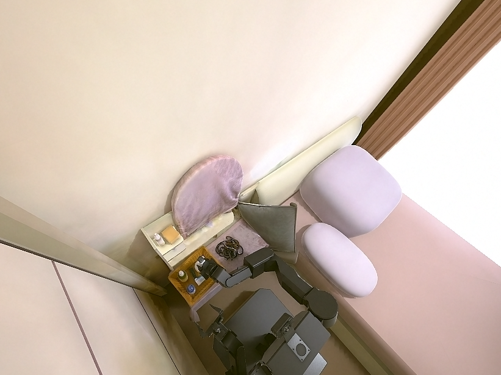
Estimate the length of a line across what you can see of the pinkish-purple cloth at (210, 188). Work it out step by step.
Real size: about 39.4 cm
Endpoints: (172, 213), (241, 168)
Size in the image = sqrt((241 - 172)^2 + (213 - 168)^2) = 82 px
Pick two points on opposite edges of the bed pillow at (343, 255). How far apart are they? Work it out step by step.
Real size: about 33.8 cm
Endpoints: (324, 275), (355, 244)
Size in the image = sqrt((355 - 324)^2 + (275 - 244)^2) = 44 px
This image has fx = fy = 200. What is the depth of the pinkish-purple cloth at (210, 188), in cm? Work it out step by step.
Depth = focal length * real size / size in the image = 200 * 39.4 / 82 = 96.1 cm
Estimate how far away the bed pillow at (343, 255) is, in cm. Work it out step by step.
Depth = focal length * real size / size in the image = 200 * 33.8 / 44 = 153.6 cm
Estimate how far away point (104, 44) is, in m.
0.354
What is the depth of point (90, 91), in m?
0.389
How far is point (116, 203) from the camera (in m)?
0.657
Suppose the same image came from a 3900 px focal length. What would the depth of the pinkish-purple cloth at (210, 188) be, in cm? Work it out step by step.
Depth = focal length * real size / size in the image = 3900 * 39.4 / 82 = 1873.9 cm
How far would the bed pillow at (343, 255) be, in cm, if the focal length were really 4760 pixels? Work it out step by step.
Depth = focal length * real size / size in the image = 4760 * 33.8 / 44 = 3656.5 cm
